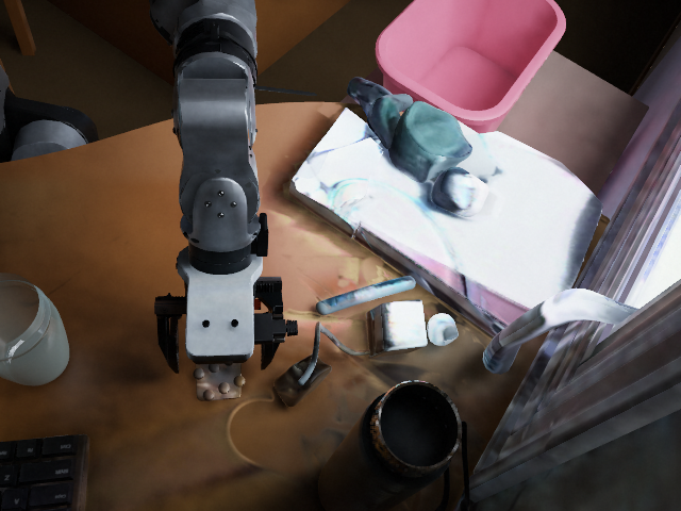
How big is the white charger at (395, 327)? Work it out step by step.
Actual size ≈ 5.6 cm
Opposite edges: (367, 331), (424, 324)
Size in pixels = √((424 − 367)² + (331 − 324)²) = 57 px
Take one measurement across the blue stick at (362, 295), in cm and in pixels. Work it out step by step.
Actual size ≈ 10.7 cm
Opposite edges: (316, 309), (414, 280)
Size in pixels = √((414 − 316)² + (309 − 280)²) = 102 px
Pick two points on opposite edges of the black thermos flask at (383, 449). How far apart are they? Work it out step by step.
Actual size ≈ 5.8 cm
Opposite edges: (353, 427), (430, 484)
Size in pixels = √((430 − 353)² + (484 − 427)²) = 96 px
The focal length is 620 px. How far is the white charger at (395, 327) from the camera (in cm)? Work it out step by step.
Depth = focal length × actual size / size in pixels = 620 × 5.6 / 57 = 60.9 cm
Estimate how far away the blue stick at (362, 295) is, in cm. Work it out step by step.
Depth = focal length × actual size / size in pixels = 620 × 10.7 / 102 = 65.0 cm
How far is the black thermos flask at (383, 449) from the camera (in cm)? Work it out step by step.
Depth = focal length × actual size / size in pixels = 620 × 5.8 / 96 = 37.5 cm
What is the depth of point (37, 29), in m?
1.730
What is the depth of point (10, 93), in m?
0.762
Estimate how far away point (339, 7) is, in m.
1.971
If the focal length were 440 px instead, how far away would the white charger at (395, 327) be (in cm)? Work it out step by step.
Depth = focal length × actual size / size in pixels = 440 × 5.6 / 57 = 43.2 cm
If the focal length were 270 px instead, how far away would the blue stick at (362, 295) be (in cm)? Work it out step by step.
Depth = focal length × actual size / size in pixels = 270 × 10.7 / 102 = 28.3 cm
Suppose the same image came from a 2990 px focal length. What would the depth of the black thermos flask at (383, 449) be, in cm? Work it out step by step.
Depth = focal length × actual size / size in pixels = 2990 × 5.8 / 96 = 180.6 cm
